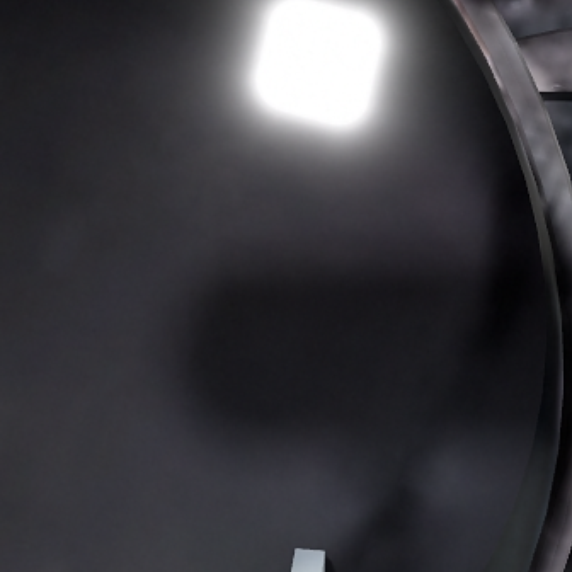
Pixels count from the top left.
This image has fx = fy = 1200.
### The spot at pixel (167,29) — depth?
20.5 centimetres

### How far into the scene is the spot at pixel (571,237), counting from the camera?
16.3 centimetres

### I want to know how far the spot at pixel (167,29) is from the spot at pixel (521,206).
6.7 centimetres

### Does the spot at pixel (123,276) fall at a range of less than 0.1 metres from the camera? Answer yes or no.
no

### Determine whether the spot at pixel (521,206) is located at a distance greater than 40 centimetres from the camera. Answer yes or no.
no

